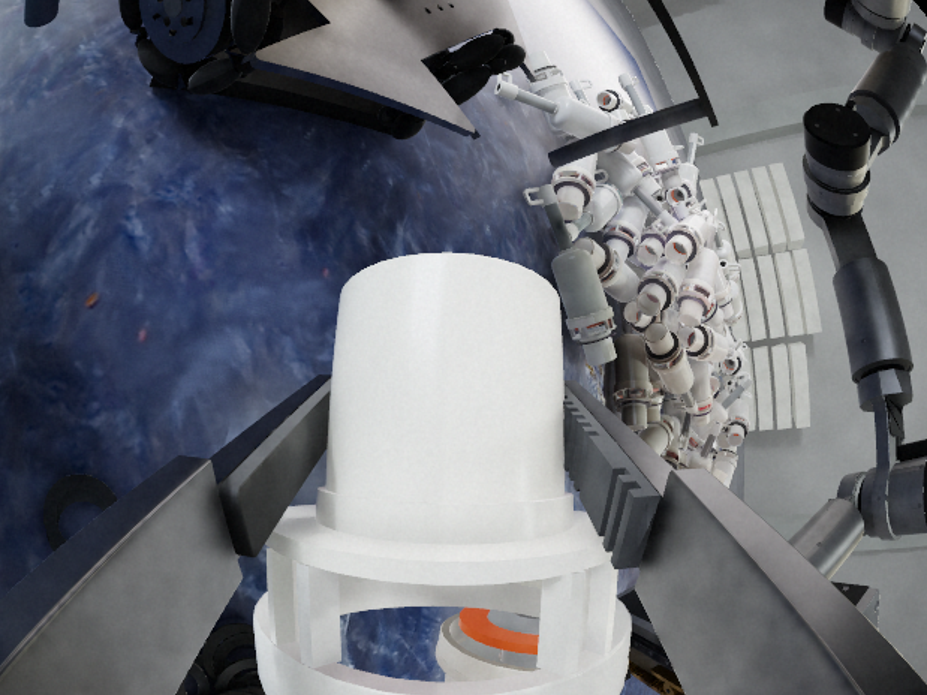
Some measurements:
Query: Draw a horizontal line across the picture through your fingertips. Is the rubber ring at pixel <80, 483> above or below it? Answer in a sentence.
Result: The rubber ring at pixel <80, 483> appears below the fingertips in the picture.
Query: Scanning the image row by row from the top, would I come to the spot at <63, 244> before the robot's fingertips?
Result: Yes.
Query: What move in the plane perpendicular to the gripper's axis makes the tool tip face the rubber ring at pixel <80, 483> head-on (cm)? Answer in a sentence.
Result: Move 25.7 centimetres left and 8.8 centimetres down to align with the rubber ring at pixel <80, 483>.
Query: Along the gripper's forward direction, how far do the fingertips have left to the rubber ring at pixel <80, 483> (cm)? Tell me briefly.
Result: Roughly 7.4 centimetres ahead of the tips.
